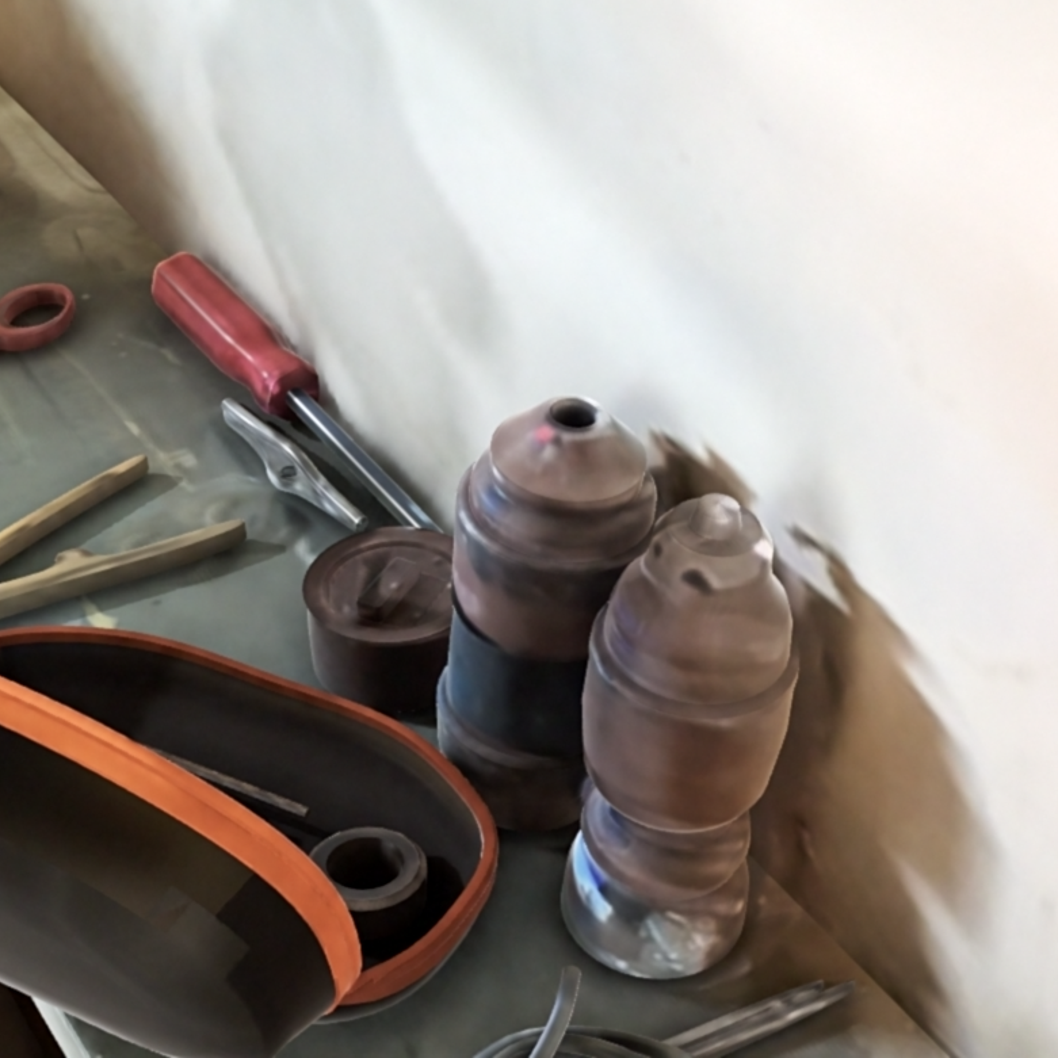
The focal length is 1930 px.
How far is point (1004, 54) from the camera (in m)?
0.36
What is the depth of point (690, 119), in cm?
44.5
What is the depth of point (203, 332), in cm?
70.5
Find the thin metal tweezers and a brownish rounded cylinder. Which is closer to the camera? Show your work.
Thin metal tweezers: pixel (714, 1035), depth ≈ 48.4 cm
Brownish rounded cylinder: pixel (679, 626), depth ≈ 43.9 cm
Compare the depths: 43.9 < 48.4
Closer: brownish rounded cylinder
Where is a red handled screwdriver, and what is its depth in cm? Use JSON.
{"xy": [233, 316], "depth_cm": 70.1}
